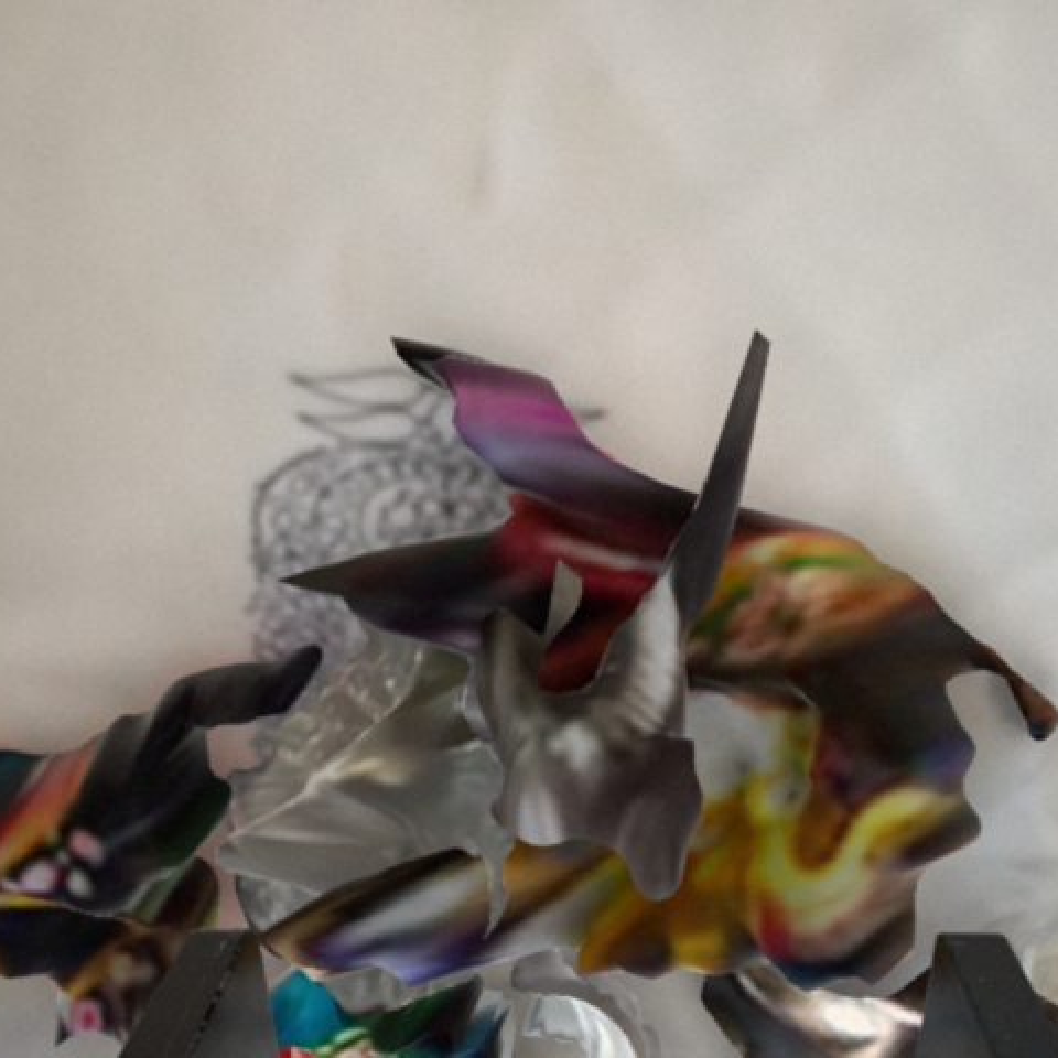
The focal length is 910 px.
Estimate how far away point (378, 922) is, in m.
0.167
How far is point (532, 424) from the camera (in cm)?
13.5
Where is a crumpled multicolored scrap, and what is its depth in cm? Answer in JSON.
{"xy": [73, 873], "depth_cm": 18.2}
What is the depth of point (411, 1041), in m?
0.207
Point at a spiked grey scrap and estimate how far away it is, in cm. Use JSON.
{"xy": [624, 728], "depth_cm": 14.1}
